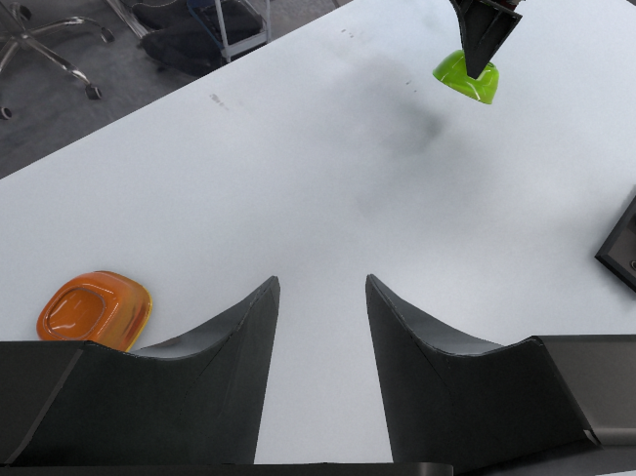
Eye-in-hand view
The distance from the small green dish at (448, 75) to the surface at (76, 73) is 60 inches.
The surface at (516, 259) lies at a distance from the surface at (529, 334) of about 4 inches.
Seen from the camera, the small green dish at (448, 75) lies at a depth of 15 inches.
